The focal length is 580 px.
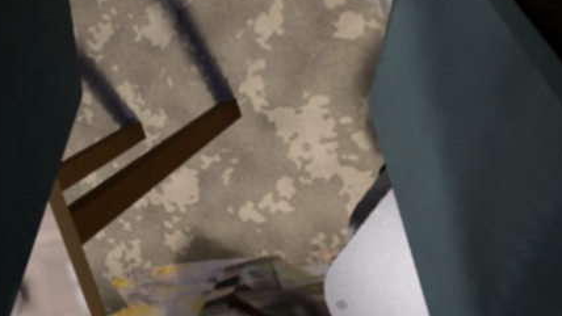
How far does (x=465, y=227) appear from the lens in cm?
4.9

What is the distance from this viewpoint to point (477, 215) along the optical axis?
47mm

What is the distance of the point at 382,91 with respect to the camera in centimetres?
7.2

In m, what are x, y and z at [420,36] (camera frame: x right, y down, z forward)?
(0.014, -0.012, 0.059)

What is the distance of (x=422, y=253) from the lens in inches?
2.33

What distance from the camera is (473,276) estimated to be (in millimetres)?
48

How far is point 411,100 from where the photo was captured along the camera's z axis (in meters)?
0.062

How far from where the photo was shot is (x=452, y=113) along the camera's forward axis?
5.1cm

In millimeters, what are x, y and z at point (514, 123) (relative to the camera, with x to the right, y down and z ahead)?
(16, -3, 41)

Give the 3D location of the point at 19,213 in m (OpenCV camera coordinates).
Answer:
(-0.024, 0.005, 0.053)

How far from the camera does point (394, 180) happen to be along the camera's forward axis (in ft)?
0.222

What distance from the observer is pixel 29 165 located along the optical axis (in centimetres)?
5.5
